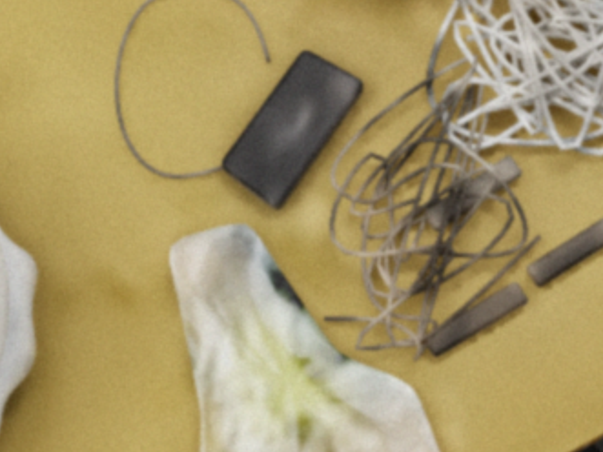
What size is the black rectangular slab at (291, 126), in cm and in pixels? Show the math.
True size ≈ 9.0 cm
Endpoints: (247, 190), (336, 65)
Apparent size = √((336 - 247)² + (190 - 65)²) = 153 px
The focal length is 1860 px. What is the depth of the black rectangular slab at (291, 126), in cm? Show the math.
Distance = focal length × true size / apparent size = 1860 × 9.0 / 153 = 109.4 cm
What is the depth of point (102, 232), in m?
1.081
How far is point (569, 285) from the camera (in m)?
1.058
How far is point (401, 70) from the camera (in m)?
1.109
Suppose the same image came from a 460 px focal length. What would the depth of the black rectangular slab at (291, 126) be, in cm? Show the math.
Distance = focal length × true size / apparent size = 460 × 9.0 / 153 = 27.1 cm
